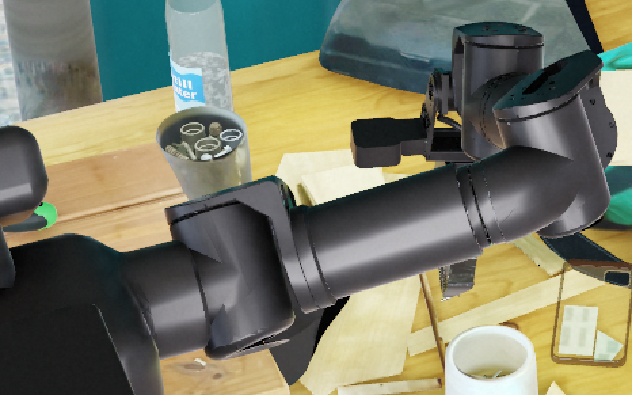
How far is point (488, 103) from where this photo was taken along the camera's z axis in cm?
295.6

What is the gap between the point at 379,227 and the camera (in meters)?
2.717

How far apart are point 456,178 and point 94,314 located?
376mm

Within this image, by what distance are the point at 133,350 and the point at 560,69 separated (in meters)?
0.495

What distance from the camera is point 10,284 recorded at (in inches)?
105.54

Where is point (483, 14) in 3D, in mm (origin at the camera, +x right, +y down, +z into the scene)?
(205, -225, 3844)

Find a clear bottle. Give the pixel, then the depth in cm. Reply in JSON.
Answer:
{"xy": [191, 33], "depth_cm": 367.6}

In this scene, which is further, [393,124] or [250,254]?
[393,124]

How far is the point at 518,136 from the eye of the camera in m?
2.739

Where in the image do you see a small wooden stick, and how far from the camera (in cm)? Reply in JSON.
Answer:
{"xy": [437, 386], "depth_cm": 339.9}

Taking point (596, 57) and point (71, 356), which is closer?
point (71, 356)

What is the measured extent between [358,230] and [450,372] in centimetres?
62.1

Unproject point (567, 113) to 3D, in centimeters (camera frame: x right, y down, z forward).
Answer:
(21.9, -7.3, 273.4)

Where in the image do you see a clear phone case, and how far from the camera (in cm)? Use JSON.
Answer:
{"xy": [612, 316], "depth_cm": 347.5}

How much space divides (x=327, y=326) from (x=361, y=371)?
0.267 feet

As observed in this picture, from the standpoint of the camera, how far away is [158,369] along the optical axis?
2.641 metres

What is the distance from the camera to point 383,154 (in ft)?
10.210

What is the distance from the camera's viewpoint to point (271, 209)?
273.0 cm

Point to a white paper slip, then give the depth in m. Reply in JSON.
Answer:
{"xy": [573, 344], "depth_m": 3.442}

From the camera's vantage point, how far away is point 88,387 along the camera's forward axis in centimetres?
245.3

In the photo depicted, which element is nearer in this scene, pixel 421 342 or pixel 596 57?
pixel 596 57
